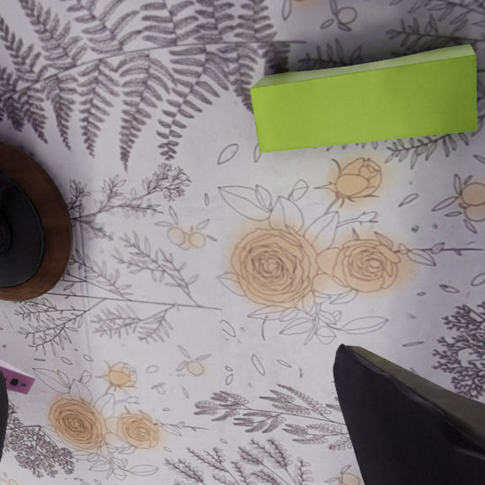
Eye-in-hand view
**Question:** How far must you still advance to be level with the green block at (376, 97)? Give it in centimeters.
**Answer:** 10.2

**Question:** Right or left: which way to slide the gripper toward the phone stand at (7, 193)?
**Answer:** left

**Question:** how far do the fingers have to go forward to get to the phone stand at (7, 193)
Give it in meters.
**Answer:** 0.155

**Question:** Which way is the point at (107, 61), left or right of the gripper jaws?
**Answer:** left

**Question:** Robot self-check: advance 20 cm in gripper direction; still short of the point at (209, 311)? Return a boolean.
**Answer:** False

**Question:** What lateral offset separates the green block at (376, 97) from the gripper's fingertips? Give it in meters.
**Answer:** right by 0.078

